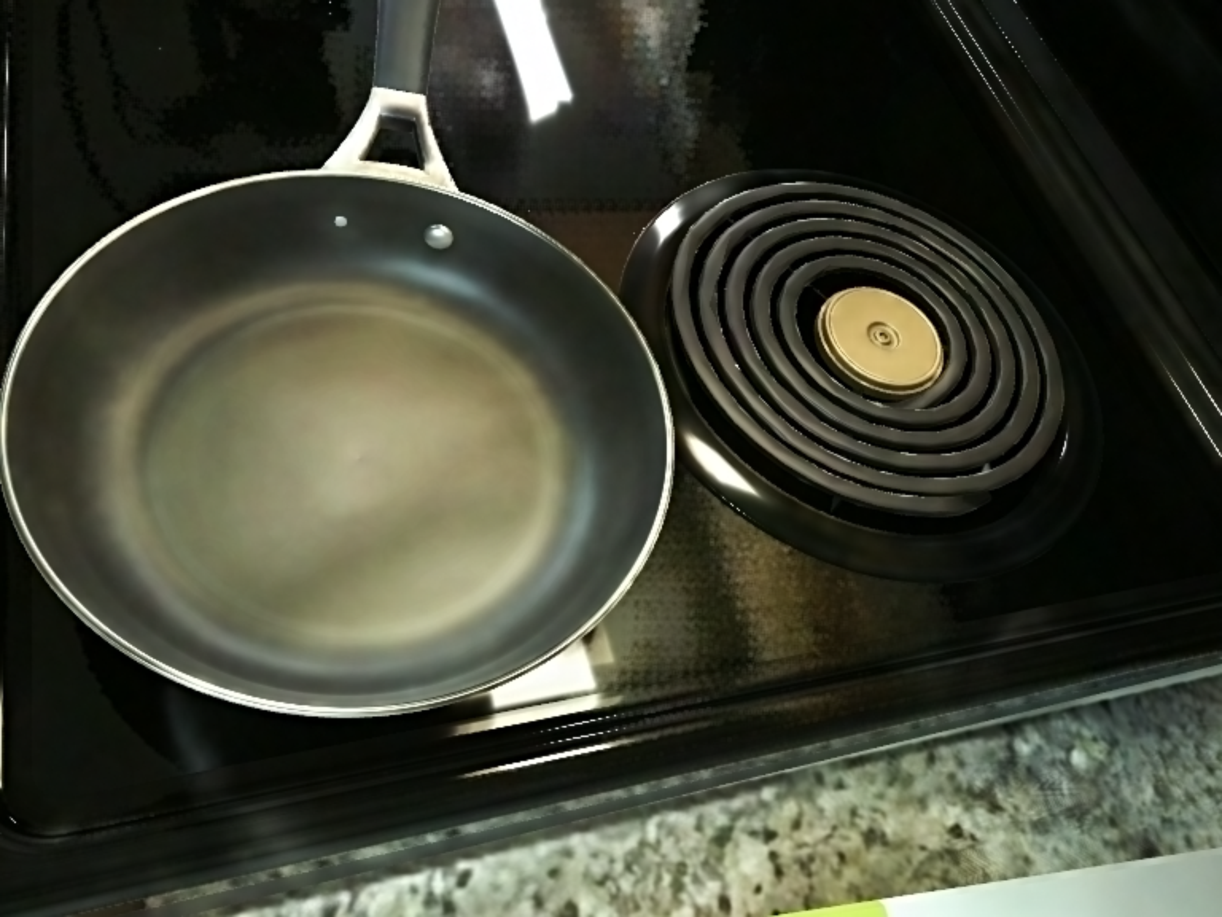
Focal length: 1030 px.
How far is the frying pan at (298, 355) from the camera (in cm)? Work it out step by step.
Physical span ≈ 21.4 cm
Opposite edges: (105, 639), (564, 247)
Span in pixels = √((564 - 105)² + (639 - 247)²) = 604 px
Distance from the camera = focal length · physical span / span in pixels = 1030 · 21.4 / 604 = 36.5 cm
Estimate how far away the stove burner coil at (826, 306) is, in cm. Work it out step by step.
Physical span ≈ 18.6 cm
Opposite edges: (722, 202), (1005, 485)
Span in pixels = √((1005 - 722)² + (485 - 202)²) = 400 px
Distance from the camera = focal length · physical span / span in pixels = 1030 · 18.6 / 400 = 47.9 cm
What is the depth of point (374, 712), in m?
0.289
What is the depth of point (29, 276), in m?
0.402
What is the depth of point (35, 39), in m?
0.468
